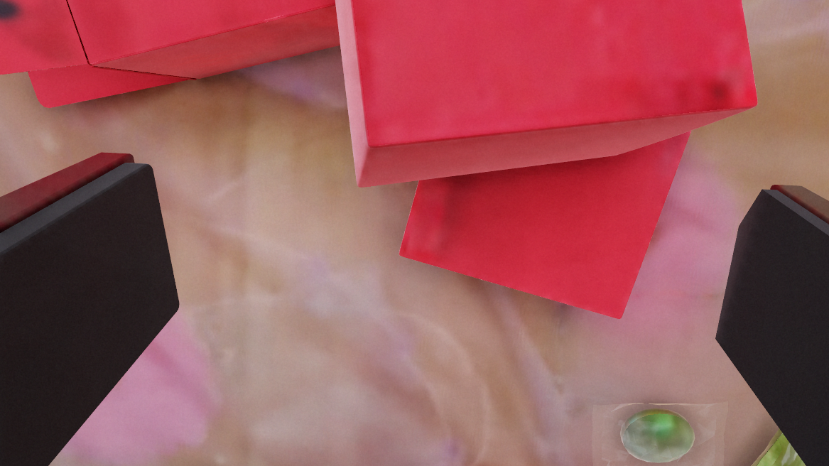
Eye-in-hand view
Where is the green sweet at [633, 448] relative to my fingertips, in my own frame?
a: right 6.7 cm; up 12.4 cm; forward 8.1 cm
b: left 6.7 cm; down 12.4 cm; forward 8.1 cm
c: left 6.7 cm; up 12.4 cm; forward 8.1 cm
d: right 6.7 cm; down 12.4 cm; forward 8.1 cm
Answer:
d
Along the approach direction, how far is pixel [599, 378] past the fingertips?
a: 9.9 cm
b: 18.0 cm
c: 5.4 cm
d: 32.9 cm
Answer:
a
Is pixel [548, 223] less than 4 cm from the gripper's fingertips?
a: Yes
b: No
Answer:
b
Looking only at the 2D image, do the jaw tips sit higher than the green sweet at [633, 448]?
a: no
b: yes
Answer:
b
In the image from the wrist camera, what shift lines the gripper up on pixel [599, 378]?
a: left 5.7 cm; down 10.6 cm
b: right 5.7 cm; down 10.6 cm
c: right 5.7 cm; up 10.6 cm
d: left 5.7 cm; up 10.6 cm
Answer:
b
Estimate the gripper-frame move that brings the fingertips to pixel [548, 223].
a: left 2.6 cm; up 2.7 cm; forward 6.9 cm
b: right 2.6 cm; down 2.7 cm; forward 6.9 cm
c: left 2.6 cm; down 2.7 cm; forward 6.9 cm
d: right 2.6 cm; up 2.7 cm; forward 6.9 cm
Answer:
b
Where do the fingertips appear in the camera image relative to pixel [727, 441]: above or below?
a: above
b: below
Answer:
a
